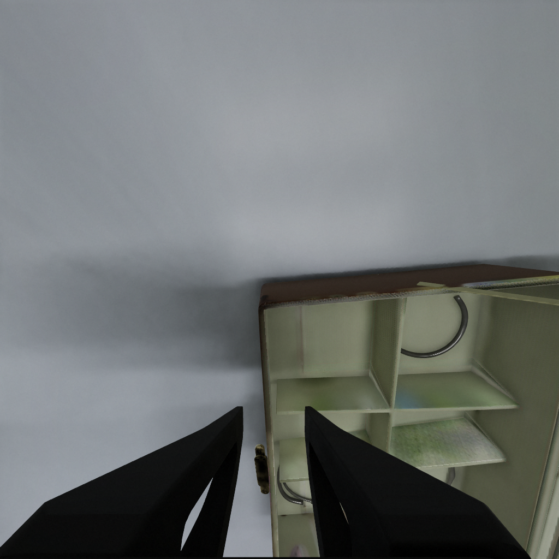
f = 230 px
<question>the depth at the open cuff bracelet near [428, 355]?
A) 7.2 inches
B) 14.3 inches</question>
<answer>A)</answer>
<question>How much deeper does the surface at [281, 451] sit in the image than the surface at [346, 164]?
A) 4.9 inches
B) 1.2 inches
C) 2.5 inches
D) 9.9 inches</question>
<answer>B)</answer>
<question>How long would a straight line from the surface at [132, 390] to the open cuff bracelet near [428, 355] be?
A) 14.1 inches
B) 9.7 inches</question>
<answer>B)</answer>
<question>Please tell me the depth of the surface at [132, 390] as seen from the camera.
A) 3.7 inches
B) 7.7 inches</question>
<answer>B)</answer>
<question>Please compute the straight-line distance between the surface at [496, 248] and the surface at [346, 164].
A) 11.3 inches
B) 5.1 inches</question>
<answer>B)</answer>
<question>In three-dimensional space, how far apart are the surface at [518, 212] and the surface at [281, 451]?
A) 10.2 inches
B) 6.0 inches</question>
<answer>A)</answer>
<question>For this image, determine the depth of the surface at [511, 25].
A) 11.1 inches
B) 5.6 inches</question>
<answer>B)</answer>
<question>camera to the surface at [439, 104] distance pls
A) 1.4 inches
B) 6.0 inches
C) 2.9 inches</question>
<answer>B)</answer>
